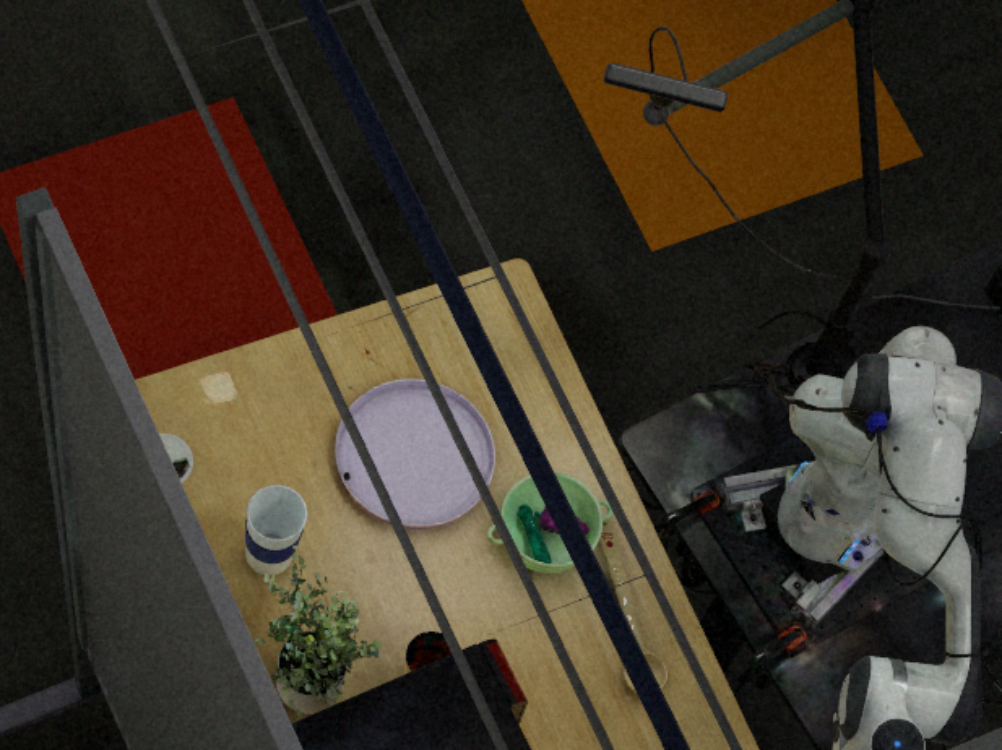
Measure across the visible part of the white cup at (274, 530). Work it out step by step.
Real span ≈ 8.8 cm
Endpoints: (245, 530), (303, 530)
Apparent span = 303 - 245 = 58 px
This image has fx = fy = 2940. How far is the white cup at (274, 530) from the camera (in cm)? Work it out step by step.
Distance from the camera = focal length × real span / apparent span = 2940 × 8.8 / 58 = 446.1 cm
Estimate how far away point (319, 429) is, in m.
4.501
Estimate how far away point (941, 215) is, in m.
5.735
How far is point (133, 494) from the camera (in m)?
3.569
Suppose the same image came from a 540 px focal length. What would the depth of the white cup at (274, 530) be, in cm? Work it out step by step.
Distance from the camera = focal length × real span / apparent span = 540 × 8.8 / 58 = 81.9 cm
